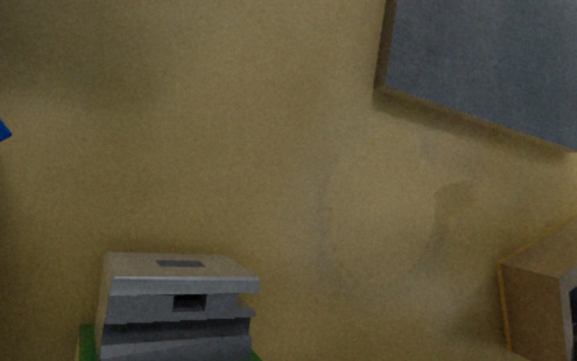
Tell me if pixel x=302, y=17 is beyond 40 centimetres from the camera. Return a boolean.
false
what is distance of pixel x=283, y=346 to the camera
19.3 centimetres
Which one is more distant from the lens: pixel x=83, y=181 or pixel x=442, y=3?
pixel x=442, y=3
How long would a straight line from pixel x=302, y=17 to pixel x=3, y=303 be?
17.4 centimetres
depth from camera for pixel x=3, y=303
13.6 centimetres
I'd like to know the distance between pixel x=283, y=346 and pixel x=83, y=181.
12.2 centimetres
Could you tell me how far apart pixel x=442, y=3 and pixel x=163, y=12 really are?
15.5 centimetres
